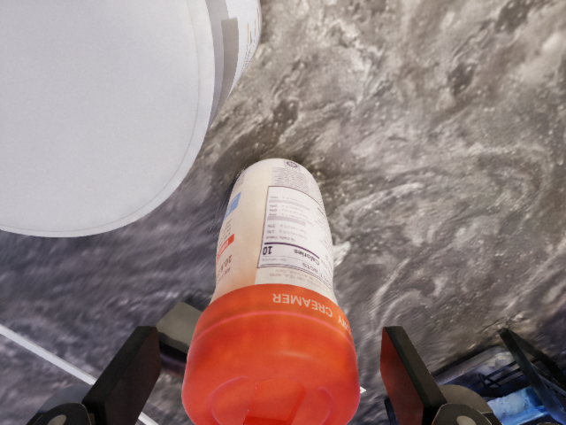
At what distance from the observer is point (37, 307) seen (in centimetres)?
34.4

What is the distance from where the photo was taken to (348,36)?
0.208 metres

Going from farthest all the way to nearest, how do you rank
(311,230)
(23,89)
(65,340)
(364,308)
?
(65,340), (364,308), (311,230), (23,89)

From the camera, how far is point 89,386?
0.094 m

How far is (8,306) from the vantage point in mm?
343

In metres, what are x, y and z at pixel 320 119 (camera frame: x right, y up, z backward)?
(0.028, 0.068, -0.237)

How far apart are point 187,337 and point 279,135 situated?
0.388 m

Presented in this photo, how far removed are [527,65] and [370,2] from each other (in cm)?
11.8

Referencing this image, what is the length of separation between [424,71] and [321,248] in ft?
0.479

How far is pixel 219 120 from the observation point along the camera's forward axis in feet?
0.777

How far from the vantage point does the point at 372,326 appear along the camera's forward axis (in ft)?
1.191

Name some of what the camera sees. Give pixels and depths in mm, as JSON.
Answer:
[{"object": "sponge holder", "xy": [535, 377], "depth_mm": 315}]

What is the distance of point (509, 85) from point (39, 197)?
0.276 meters

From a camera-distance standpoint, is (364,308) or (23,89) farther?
(364,308)

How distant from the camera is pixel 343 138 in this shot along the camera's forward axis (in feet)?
0.802

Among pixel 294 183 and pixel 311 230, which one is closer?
pixel 311 230

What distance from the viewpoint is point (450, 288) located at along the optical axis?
1.086 feet

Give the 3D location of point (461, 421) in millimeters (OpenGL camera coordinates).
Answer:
(42, -50, -76)
